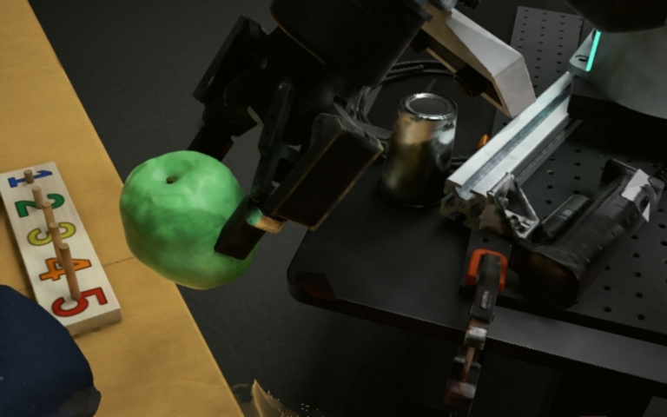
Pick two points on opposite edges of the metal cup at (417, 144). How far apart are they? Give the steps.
Real size: about 10.9 cm
Edge pixels: (411, 209), (423, 91)
Size in the image = sqrt((423 - 411)^2 + (209 - 91)^2) = 119 px
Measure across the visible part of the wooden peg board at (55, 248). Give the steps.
Real size: about 5.5 cm
Edge pixels: (23, 263), (86, 234)
Size in the image = sqrt((86 - 23)^2 + (263 - 234)^2) = 69 px
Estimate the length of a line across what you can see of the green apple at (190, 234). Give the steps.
Real size: about 8.1 cm
Edge pixels: (169, 152), (204, 289)
Size in the image = sqrt((204 - 169)^2 + (289 - 152)^2) = 141 px
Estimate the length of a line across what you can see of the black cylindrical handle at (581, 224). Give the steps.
Real size: about 5.7 cm
Edge pixels: (560, 206), (615, 254)
Size in the image = sqrt((615 - 560)^2 + (254 - 206)^2) = 73 px
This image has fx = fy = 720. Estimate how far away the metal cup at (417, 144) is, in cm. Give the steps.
Distance from the camera = focal length * real size / size in the image = 720 * 10.9 / 119 = 65.9 cm
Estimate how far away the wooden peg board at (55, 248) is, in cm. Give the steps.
Distance from the camera = focal length * real size / size in the image = 720 * 5.5 / 69 = 57.4 cm
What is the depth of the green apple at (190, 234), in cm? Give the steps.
Distance from the camera = focal length * real size / size in the image = 720 * 8.1 / 141 = 41.4 cm
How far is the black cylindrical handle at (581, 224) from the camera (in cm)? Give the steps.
Distance from the camera = focal length * real size / size in the image = 720 * 5.7 / 73 = 56.2 cm
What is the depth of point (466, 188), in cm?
63.7
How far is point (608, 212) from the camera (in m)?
0.591
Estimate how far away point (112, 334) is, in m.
0.540
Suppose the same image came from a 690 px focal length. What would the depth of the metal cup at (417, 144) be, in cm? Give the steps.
Distance from the camera = focal length * real size / size in the image = 690 * 10.9 / 119 = 63.2 cm
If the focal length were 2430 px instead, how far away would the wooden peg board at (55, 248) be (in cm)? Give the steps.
Distance from the camera = focal length * real size / size in the image = 2430 * 5.5 / 69 = 193.7 cm
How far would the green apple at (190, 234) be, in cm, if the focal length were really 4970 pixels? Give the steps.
Distance from the camera = focal length * real size / size in the image = 4970 * 8.1 / 141 = 285.5 cm
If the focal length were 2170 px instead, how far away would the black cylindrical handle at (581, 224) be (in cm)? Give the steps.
Distance from the camera = focal length * real size / size in the image = 2170 * 5.7 / 73 = 169.4 cm
